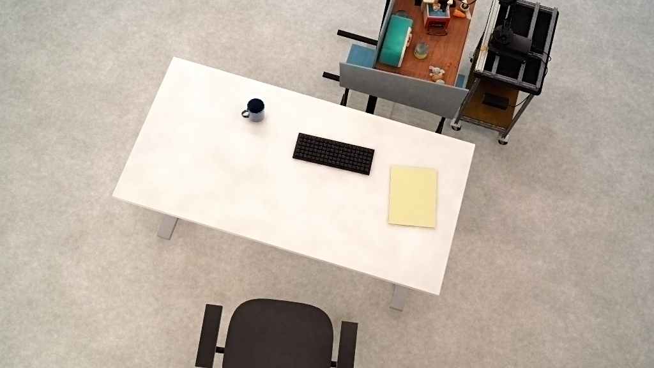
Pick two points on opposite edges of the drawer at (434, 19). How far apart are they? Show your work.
Real span ≈ 13.4 cm
Endpoints: (424, 19), (450, 19)
Span in pixels = 450 − 424 = 26 px
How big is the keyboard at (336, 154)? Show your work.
Real span ≈ 35.6 cm
Endpoints: (295, 145), (371, 162)
Span in pixels = √((371 − 295)² + (162 − 145)²) = 78 px
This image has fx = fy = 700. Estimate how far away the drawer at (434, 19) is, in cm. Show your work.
Distance = focal length × real span ÷ span in pixels = 700 × 13.4 ÷ 26 = 360.8 cm
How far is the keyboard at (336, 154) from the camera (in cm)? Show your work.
Distance = focal length × real span ÷ span in pixels = 700 × 35.6 ÷ 78 = 319.5 cm
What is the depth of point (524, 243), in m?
3.877
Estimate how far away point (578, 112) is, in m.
4.194
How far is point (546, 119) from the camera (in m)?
4.164
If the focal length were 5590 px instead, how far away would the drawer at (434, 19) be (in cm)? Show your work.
Distance = focal length × real span ÷ span in pixels = 5590 × 13.4 ÷ 26 = 2881.0 cm
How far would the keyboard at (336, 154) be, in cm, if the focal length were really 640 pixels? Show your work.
Distance = focal length × real span ÷ span in pixels = 640 × 35.6 ÷ 78 = 292.1 cm
